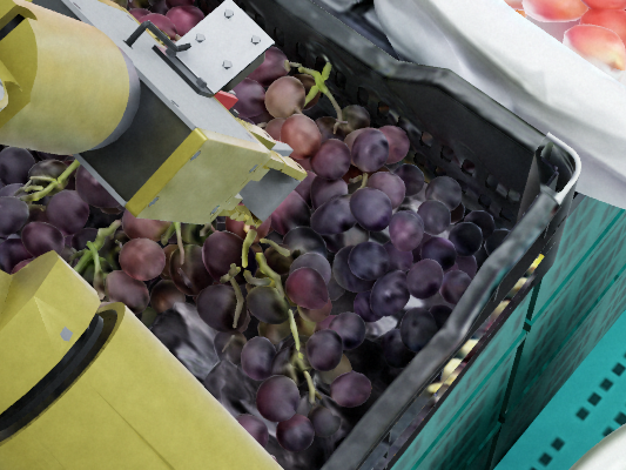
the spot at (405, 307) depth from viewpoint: 124 centimeters
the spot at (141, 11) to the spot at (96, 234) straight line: 16 centimeters
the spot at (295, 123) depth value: 121 centimeters
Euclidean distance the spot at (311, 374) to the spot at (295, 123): 16 centimeters
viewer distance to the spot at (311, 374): 120 centimeters
